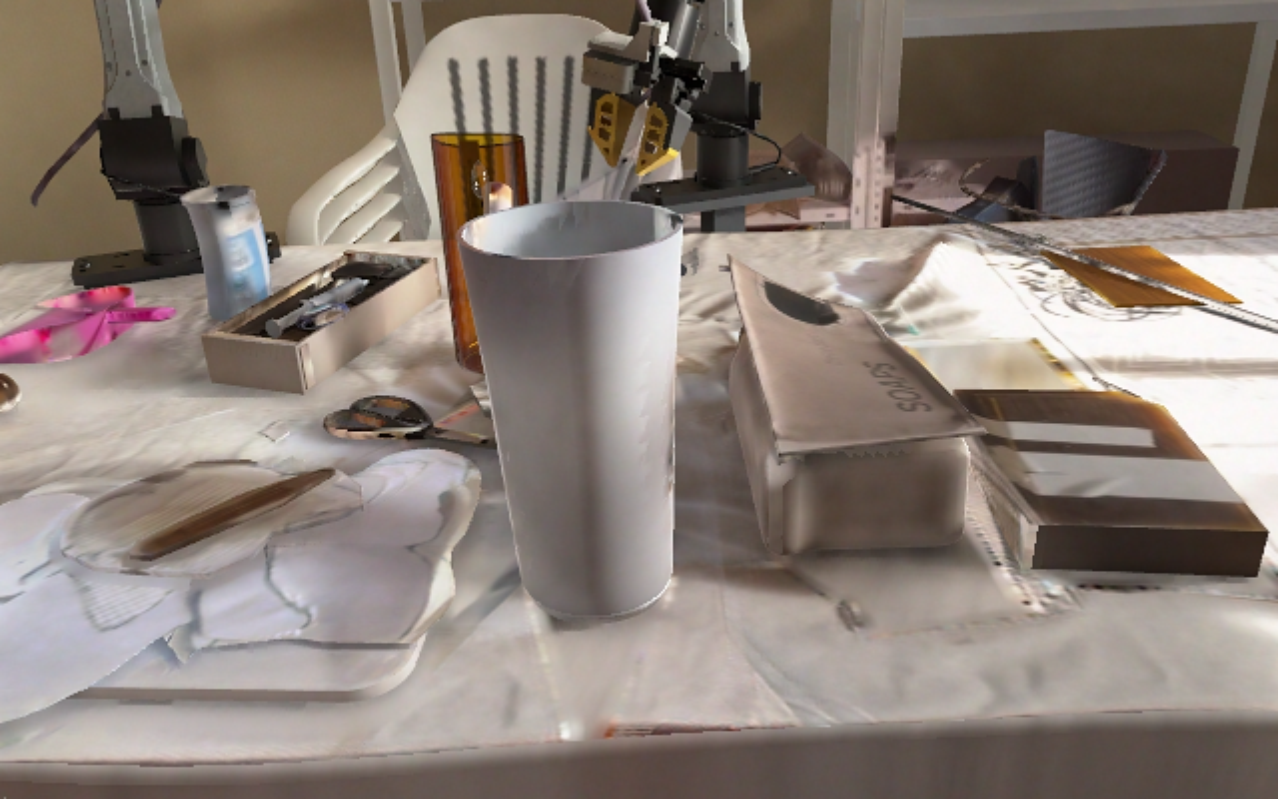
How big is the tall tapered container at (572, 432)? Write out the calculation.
Real span ≈ 21.5 cm
Edges: (569, 199), (569, 621)
Apparent span = 621 - 199 = 422 px
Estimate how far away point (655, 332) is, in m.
0.499
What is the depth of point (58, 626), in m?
0.555
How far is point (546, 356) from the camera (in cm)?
48.6
